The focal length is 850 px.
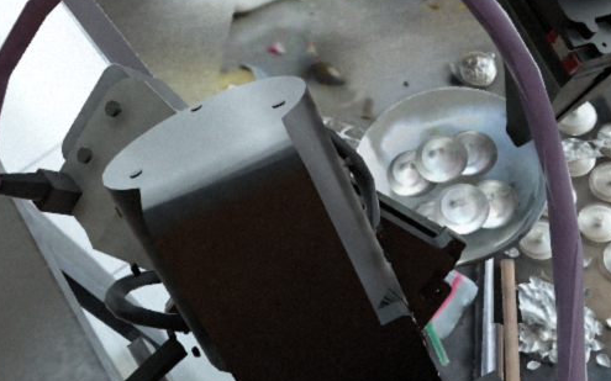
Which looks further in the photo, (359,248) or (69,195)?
(69,195)

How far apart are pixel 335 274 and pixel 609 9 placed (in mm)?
238

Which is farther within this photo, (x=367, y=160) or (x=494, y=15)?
(x=367, y=160)

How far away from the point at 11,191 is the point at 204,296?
0.129 meters

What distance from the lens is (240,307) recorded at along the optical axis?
0.615ft

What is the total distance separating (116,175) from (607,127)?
1.419 feet

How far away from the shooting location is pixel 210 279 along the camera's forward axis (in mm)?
184

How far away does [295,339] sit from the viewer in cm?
19.2

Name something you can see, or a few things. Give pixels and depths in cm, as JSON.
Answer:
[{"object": "wooden stick", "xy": [511, 345], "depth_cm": 50.5}]

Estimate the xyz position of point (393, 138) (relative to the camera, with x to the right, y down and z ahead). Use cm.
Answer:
(4.9, -2.9, 47.2)

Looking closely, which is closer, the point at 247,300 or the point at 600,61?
the point at 247,300

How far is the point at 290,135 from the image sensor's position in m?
0.199

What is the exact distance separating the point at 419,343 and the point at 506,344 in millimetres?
328

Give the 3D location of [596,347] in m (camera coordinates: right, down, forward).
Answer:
(0.176, 0.095, 0.500)

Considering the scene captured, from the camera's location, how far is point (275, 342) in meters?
0.192

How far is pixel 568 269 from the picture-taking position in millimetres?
181

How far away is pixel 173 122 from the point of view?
235 mm

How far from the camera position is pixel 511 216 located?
44.2 cm
